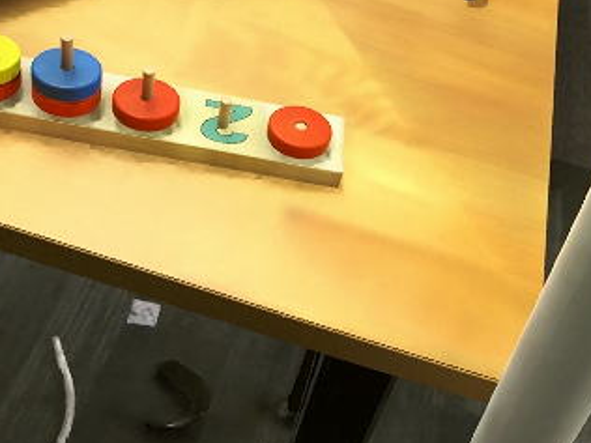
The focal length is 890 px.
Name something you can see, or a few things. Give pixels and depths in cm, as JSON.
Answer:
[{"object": "wooden ring stacking board", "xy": [244, 139], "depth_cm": 47.6}, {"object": "blue ring", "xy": [86, 79], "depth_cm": 45.4}, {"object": "yellow ring", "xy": [10, 62], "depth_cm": 45.2}]

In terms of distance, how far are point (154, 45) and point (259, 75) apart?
66mm

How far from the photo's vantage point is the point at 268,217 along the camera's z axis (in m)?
0.456

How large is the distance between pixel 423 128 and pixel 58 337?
99.8 centimetres

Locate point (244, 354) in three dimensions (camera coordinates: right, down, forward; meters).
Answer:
(-0.083, 0.215, 1.450)

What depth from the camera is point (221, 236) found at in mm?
442

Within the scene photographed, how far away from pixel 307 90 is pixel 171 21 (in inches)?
3.93

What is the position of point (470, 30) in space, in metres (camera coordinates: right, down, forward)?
(0.124, -0.135, 0.622)

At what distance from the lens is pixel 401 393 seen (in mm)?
1450

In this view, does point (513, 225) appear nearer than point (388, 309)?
No

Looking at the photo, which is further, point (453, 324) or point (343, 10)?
point (343, 10)

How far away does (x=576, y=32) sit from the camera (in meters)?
2.393

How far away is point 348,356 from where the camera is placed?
424 millimetres

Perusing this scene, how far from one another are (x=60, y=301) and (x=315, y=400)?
102.4 centimetres

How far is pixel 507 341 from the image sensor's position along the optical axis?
428 mm

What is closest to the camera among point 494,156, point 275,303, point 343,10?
point 275,303

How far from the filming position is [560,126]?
207.0 centimetres

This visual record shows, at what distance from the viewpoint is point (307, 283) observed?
431 millimetres
